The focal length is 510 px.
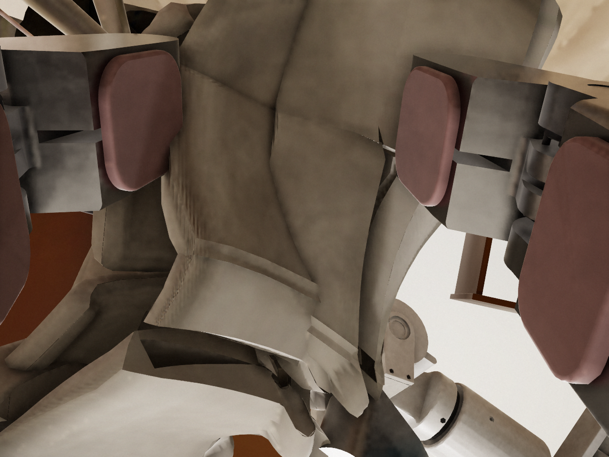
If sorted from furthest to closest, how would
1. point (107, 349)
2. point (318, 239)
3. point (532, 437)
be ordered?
1. point (532, 437)
2. point (107, 349)
3. point (318, 239)

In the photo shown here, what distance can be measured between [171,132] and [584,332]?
0.10 meters

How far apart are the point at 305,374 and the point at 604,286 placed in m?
0.11

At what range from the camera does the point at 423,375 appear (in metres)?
0.65

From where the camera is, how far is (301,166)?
16.0 centimetres

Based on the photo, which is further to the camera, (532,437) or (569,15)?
(569,15)

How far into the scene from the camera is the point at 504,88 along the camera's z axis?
0.10 metres

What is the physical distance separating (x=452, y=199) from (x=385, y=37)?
72 millimetres

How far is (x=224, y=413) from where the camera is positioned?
146 mm

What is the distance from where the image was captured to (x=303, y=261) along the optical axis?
154 millimetres

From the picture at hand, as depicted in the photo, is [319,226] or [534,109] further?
[319,226]

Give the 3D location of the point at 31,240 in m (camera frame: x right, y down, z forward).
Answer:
(-0.978, 0.042, 1.831)

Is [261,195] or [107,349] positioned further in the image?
[107,349]

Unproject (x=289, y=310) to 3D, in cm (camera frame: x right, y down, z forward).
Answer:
(-0.4, 2.3, 14.4)

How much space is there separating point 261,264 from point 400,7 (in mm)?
91

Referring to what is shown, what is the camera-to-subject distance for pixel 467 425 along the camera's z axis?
0.59 metres

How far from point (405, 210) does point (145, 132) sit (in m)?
0.09

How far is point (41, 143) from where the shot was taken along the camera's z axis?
0.10 meters

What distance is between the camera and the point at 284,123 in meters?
0.16

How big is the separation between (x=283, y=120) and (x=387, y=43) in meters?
0.04

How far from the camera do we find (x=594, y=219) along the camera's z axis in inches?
2.38

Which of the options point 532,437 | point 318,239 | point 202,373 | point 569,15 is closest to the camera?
point 202,373

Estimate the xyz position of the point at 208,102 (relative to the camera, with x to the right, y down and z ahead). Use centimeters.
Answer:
(-2.7, -3.6, 14.4)
